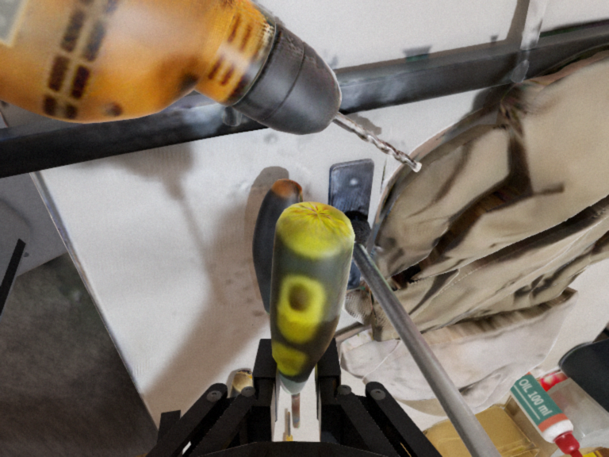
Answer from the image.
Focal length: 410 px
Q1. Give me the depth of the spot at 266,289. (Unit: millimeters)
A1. It's 294 mm away.

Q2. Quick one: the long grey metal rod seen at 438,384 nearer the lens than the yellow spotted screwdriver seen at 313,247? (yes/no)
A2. No.

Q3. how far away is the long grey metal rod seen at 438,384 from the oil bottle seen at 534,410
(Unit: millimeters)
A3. Roughly 393 mm in a straight line.

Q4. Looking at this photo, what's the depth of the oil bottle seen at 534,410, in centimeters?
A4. 50.7 cm, roughly.

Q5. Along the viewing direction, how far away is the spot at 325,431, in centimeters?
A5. Roughly 12.2 cm from the viewpoint.

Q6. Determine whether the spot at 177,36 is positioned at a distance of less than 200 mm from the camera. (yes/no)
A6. Yes.

